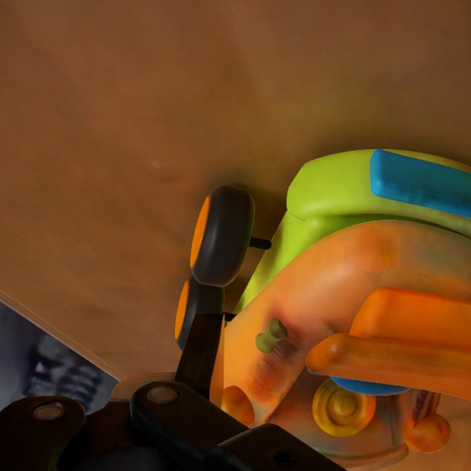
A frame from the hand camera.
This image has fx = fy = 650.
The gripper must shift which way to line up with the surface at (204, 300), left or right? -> In this image, the surface at (204, 300) sits on the gripper's left.
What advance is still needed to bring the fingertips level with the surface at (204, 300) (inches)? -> Along where the gripper points, the separation between its tips and the surface at (204, 300) is 1.5 inches.
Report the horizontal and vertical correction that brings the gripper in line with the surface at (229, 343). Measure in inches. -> Centering the claw on the surface at (229, 343) means moving it 1.7 inches to the left and 0.5 inches down.
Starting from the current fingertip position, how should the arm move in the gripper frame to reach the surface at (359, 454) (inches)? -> The TCP reaches the surface at (359, 454) after a tool-frame translation of 0.2 inches to the left, 1.7 inches down and 0.3 inches forward.
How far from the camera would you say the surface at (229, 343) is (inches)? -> The scene depth at the surface at (229, 343) is 7.5 inches.
